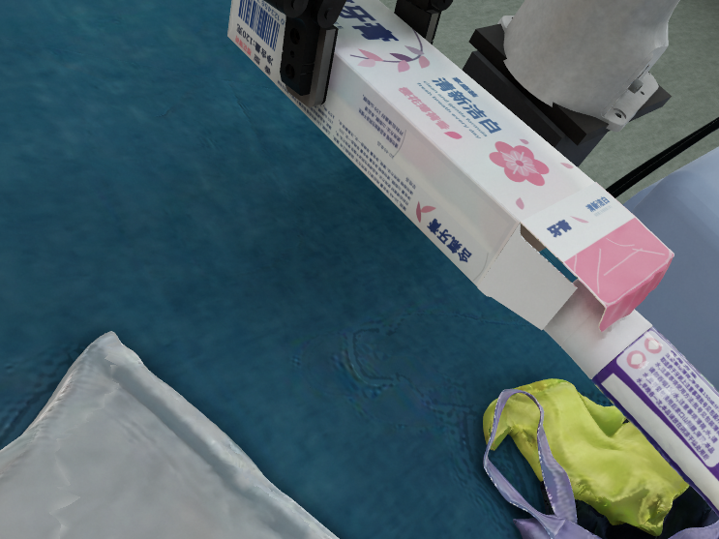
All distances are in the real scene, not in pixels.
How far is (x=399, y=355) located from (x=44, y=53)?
1.124 ft

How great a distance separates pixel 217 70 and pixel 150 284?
226mm

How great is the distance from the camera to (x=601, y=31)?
0.627 m

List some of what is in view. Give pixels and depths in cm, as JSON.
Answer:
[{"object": "purple toothpaste tube", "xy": [638, 379], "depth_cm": 24.1}, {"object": "toothpaste box", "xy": [520, 200], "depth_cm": 24.9}]

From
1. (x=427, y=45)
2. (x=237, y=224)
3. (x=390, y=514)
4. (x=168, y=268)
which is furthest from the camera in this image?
(x=237, y=224)

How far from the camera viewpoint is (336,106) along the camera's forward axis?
0.962 feet

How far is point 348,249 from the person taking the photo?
0.476m

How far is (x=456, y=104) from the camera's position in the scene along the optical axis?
0.280 metres

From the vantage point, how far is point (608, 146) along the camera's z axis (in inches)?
82.22

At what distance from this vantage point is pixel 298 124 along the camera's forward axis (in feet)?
1.768

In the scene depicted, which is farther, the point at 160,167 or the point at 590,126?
the point at 590,126

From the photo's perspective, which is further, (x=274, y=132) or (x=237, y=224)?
(x=274, y=132)

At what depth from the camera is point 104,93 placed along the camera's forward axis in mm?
484

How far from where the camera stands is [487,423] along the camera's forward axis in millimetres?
420

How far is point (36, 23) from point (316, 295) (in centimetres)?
30.6

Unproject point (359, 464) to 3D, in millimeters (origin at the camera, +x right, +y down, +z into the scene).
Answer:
(0, 113, 380)

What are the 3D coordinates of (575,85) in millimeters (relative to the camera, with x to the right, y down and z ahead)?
(220, -187, 665)
